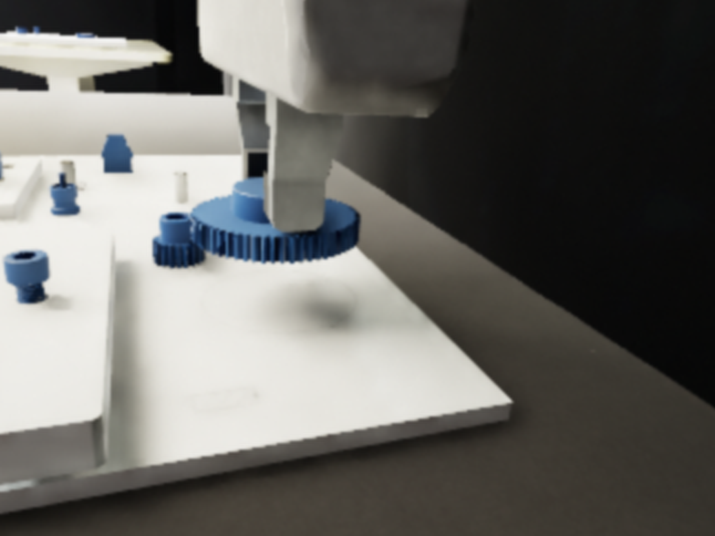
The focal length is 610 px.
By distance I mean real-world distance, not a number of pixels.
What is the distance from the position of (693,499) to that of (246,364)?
0.132 metres

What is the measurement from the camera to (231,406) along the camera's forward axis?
0.175m

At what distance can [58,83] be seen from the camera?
1822 millimetres

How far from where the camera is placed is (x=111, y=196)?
0.373 meters

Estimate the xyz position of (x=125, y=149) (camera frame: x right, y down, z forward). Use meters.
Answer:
(-0.159, -0.081, 0.423)

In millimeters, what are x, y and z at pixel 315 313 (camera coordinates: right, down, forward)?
(-16, 17, 235)

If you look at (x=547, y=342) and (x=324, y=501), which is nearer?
(x=324, y=501)

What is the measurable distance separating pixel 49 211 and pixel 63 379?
0.209 meters

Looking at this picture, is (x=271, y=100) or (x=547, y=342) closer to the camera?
(x=271, y=100)

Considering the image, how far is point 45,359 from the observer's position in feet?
0.549

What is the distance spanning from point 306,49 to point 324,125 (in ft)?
0.216

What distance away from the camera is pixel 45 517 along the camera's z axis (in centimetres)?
14.2

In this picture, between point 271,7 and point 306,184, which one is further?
point 306,184

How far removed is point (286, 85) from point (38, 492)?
0.108 metres

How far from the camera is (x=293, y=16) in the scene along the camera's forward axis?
0.118 meters

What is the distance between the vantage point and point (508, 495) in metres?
0.156

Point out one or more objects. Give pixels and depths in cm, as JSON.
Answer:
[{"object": "small blue fastener", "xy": [18, 273], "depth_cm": 19.3}, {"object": "large blue round gear", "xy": [240, 211], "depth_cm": 22.1}]

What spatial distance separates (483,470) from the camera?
0.539 ft
